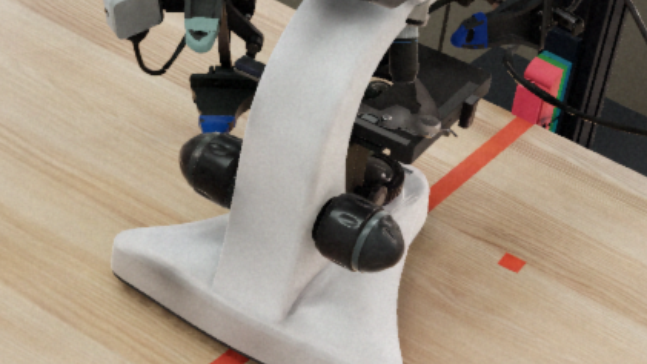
Q: quick q: point (105, 99) farther from cam than point (395, 94)?
A: Yes.
Q: So how far away from us is point (408, 174) in this picture? I need it in m.
A: 1.52
Q: Compute the depth of point (114, 165) in camera coordinates. I need it in m.
A: 1.58
Q: Which of point (242, 128) and point (394, 129) is at the greater distance from the camera?
A: point (242, 128)
